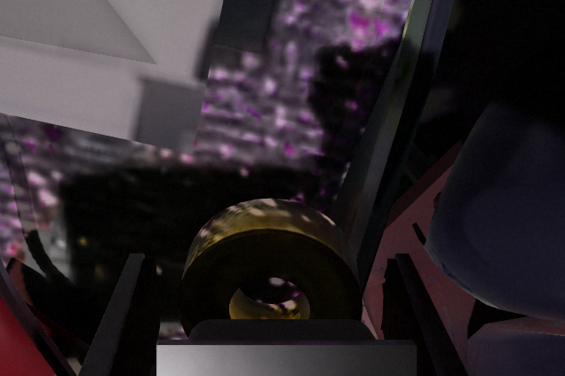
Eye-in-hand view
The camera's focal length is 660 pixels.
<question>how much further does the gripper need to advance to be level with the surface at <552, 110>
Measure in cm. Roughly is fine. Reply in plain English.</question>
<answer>16 centimeters in the pointing direction.</answer>
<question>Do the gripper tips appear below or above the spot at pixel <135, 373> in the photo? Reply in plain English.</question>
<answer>In the photo, the gripper tips are above the spot at pixel <135, 373>.</answer>
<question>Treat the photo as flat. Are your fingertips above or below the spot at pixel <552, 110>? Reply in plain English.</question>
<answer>The fingertips appear below the spot at pixel <552, 110> in the photo.</answer>
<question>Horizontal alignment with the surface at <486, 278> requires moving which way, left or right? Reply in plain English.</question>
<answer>Right, that's it.</answer>
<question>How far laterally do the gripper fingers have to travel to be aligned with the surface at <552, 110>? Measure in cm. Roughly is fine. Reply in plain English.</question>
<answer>Best guess: 14 centimeters to the right.</answer>
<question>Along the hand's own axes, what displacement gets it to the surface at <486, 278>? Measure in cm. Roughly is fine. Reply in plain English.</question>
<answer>Shift 11 centimeters to the right, 9 centimeters down and 14 centimeters forward.</answer>
